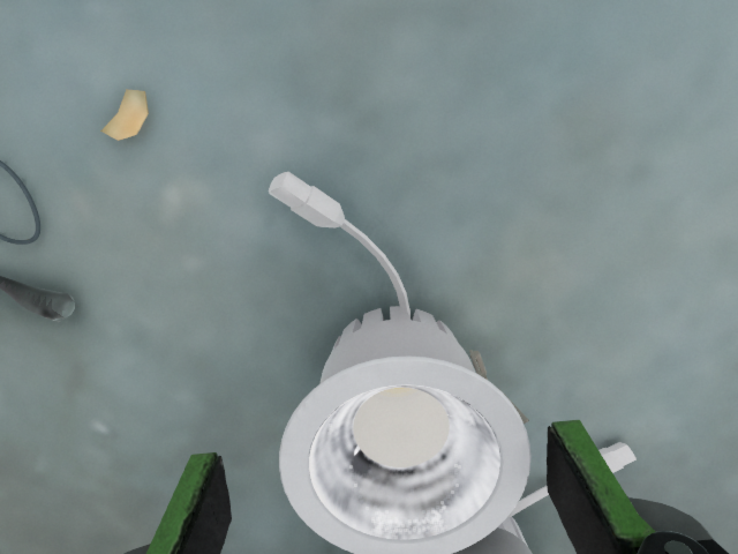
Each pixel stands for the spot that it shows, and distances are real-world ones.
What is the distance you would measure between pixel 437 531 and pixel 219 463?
0.063m

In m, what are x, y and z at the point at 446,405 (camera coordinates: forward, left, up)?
(0.146, -0.022, -0.036)

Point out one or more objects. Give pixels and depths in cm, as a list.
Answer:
- white led fixture [383, 425]: 14.7 cm

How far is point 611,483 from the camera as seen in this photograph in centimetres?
11.2

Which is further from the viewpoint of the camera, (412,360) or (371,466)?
(371,466)

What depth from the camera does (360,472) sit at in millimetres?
151

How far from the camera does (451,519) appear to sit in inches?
5.66

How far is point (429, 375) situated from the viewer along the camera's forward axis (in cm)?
12.4

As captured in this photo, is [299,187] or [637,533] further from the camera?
[299,187]

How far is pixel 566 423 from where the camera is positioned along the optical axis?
0.133 metres

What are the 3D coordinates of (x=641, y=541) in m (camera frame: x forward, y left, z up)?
(0.099, -0.053, -0.051)

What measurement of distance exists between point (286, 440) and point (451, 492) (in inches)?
2.04

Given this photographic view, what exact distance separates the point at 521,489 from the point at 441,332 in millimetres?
49

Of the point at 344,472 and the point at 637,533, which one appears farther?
the point at 344,472

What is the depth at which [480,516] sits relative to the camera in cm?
13.9

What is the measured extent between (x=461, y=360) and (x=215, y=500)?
0.076 m

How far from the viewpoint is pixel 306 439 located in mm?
131

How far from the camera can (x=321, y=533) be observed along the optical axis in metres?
0.142
